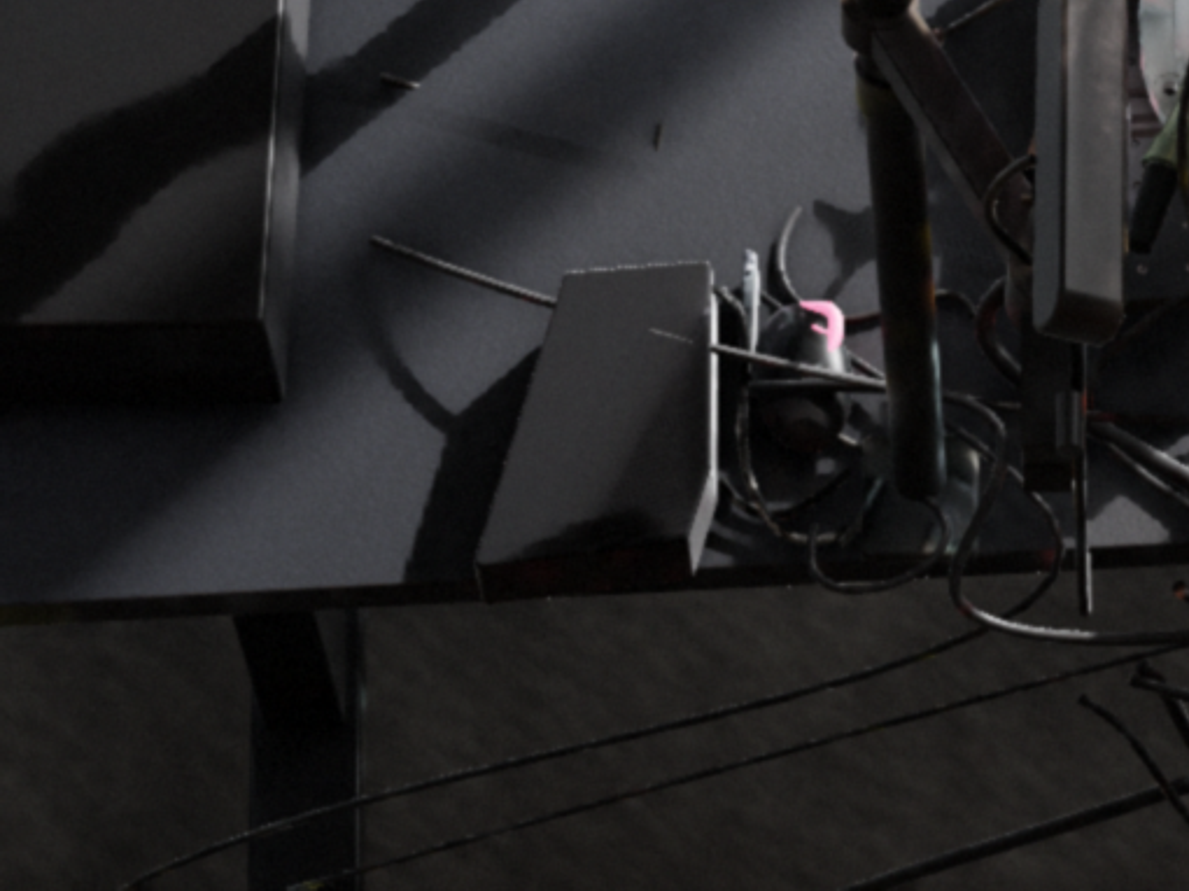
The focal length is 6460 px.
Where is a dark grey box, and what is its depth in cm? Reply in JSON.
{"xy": [597, 465], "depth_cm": 329.9}
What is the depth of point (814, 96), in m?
3.46
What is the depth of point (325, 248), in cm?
341.5
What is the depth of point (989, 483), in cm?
331.5
